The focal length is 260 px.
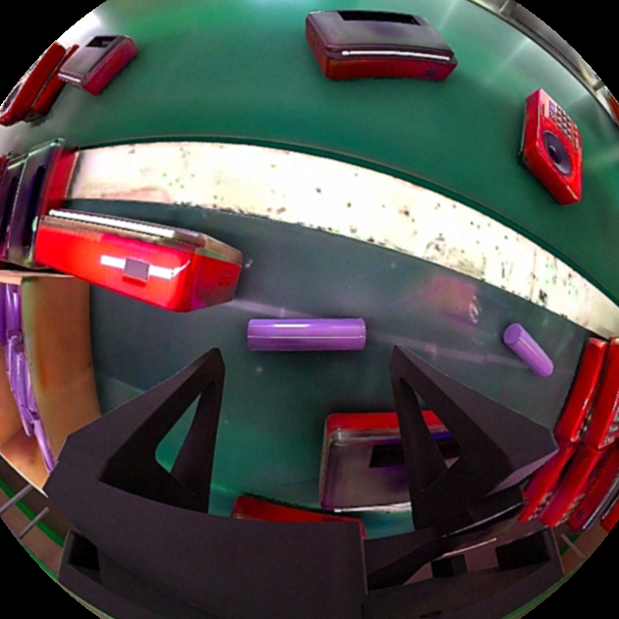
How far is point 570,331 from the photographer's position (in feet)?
0.52

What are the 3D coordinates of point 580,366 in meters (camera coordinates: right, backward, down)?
(0.284, -0.155, 0.059)

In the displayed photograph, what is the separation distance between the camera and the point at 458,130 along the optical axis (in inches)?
5.71

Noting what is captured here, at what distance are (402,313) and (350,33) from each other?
20.9 centimetres

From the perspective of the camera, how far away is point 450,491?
5.4cm

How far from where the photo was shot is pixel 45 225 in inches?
2.97

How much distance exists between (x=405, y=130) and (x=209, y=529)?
221 millimetres

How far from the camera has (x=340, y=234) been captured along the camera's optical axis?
0.483ft

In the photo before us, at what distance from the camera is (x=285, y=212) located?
145 mm

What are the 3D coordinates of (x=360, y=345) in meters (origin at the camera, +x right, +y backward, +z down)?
(0.028, -0.140, 0.020)

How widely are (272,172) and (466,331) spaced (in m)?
0.17

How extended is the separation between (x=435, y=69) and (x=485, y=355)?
0.23 m

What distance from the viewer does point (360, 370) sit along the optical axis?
0.16 m

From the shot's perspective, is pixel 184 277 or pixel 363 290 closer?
pixel 184 277

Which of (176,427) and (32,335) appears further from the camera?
(176,427)

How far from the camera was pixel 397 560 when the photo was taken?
4.9cm

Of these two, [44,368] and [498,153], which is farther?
[498,153]
